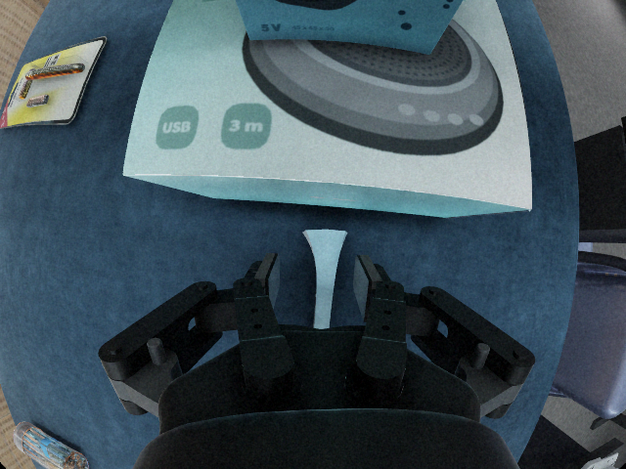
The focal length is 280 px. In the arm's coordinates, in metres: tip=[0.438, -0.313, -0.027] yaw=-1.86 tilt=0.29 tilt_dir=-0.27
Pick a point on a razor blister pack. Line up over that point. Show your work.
Razor blister pack: pixel (53, 86)
Where the gripper would land: (317, 272)
Error right in the image: about -0.288 m
Error up in the image: about 0.175 m
Image right, in the arm's axes = (cos(yaw), sin(yaw)) = (cos(-1.86), sin(-1.86)) = (-0.285, -0.958)
Image up, in the arm's axes = (-sin(yaw), cos(yaw)) = (0.958, -0.285)
Move = error right * image right + error up * image up = -0.288 * (-0.285, -0.958) + 0.175 * (0.958, -0.285) = (0.250, 0.226) m
Goal = tip + move = (0.438, -0.313) + (0.250, 0.226) = (0.688, -0.087) m
Distance to move = sqrt(0.250^2 + 0.226^2) = 0.337 m
Lined up before moving (within 0.02 m)? 0.337 >= 0.02, so no
